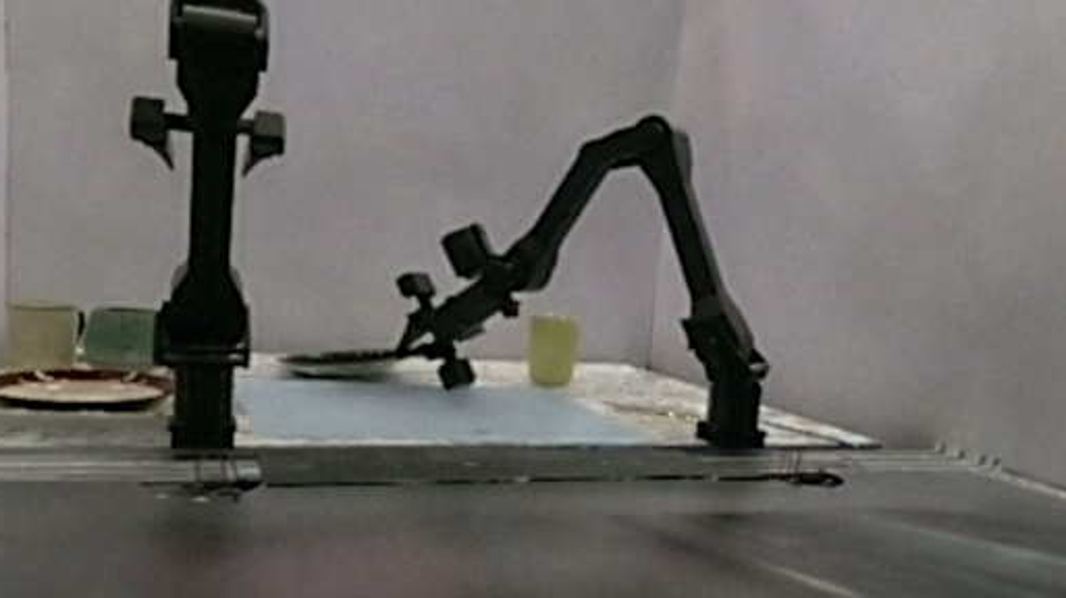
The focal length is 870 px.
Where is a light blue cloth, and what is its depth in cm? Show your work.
Position in the image: (499, 408)
Edge pixels: (243, 407), (604, 416)
Size in pixels = √((604 - 243)² + (416 - 407)²) = 361 px
Real size ≈ 46.6 cm
Depth = focal length · real size / size in pixels = 870 · 46.6 / 361 = 112.3 cm
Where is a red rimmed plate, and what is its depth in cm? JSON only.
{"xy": [86, 395], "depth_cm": 101.0}
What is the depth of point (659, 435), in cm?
108.6
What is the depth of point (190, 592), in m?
0.515
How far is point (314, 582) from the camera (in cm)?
54.5
